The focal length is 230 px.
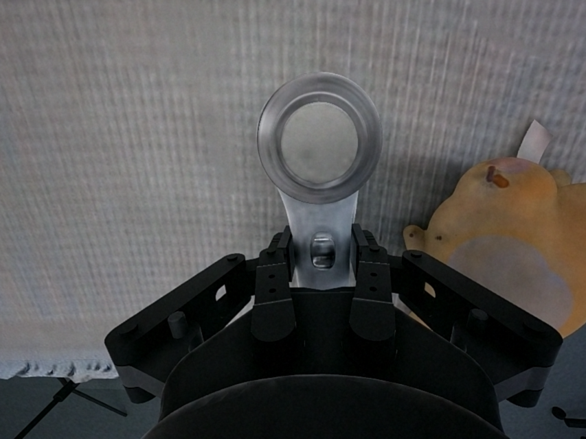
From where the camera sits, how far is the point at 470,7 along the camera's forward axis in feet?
0.496

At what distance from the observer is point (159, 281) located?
0.259 m

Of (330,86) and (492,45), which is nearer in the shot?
(330,86)

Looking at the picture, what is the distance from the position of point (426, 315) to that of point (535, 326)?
0.127 feet

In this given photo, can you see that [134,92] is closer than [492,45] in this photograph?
No

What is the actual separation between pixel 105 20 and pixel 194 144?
100 mm

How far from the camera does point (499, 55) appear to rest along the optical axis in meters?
0.158

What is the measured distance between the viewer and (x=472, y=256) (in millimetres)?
144

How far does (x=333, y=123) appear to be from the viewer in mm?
85

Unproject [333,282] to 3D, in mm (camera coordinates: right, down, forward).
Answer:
(25, 36, 132)

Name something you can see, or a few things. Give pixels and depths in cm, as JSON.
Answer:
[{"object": "tripod", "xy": [64, 390], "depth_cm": 127.8}]

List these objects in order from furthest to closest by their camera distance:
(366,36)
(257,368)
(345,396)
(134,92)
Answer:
(134,92) → (366,36) → (257,368) → (345,396)

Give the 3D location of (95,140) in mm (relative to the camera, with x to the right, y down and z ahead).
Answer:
(-165, -67, 216)

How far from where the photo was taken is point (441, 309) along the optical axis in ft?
0.283

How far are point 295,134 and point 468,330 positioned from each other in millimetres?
90

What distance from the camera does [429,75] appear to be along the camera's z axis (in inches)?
6.60

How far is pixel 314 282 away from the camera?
0.443 feet

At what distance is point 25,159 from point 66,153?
0.039 m
